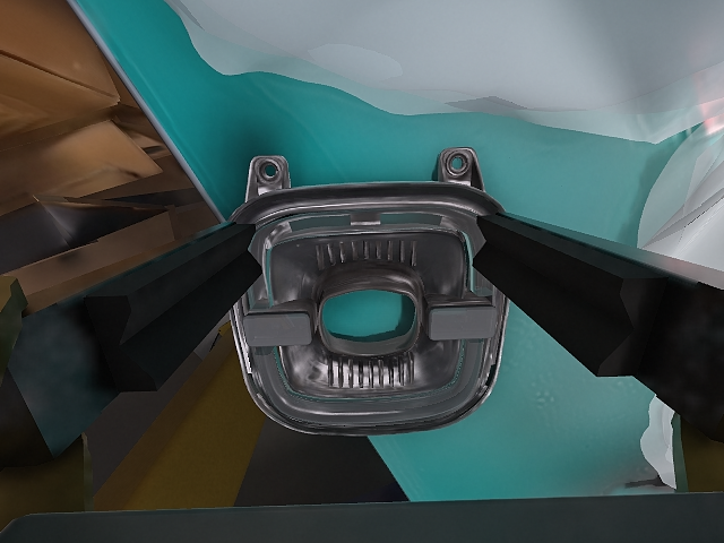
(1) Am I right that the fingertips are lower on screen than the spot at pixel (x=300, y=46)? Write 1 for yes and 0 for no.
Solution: 1
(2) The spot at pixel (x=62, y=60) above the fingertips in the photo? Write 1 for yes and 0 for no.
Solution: 1
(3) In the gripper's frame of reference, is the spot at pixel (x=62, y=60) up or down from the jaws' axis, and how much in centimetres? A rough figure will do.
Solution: up 14
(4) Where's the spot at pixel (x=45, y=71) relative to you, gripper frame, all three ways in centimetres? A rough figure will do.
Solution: left 33, then up 12, then forward 24
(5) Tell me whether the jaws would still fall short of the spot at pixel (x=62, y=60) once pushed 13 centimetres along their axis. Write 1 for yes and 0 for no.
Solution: 1
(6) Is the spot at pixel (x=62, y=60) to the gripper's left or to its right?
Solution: left
